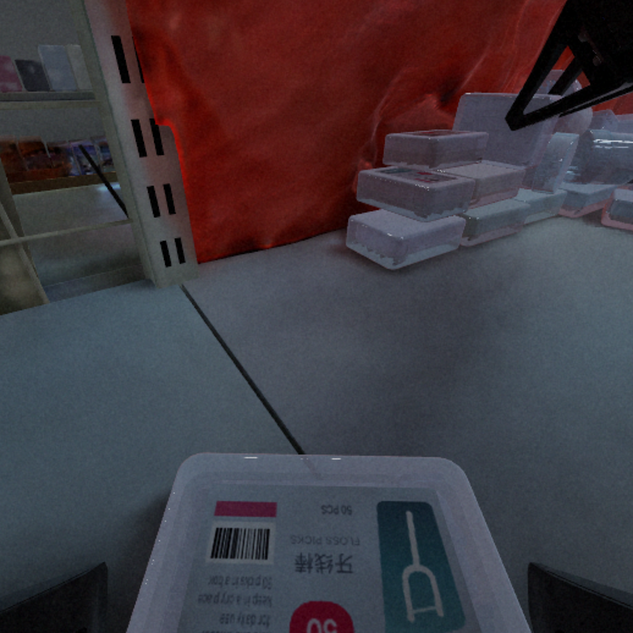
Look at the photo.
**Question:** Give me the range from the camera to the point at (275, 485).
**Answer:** ~9.0 cm

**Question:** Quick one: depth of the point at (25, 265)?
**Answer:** ~20.0 cm

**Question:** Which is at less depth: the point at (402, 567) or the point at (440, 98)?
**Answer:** The point at (402, 567)

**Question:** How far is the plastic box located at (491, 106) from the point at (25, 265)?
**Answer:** ~39.1 cm

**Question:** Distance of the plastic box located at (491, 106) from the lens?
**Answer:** ~31.2 cm

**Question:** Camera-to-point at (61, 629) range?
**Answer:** ~5.9 cm

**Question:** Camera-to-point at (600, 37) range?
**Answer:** ~22.4 cm

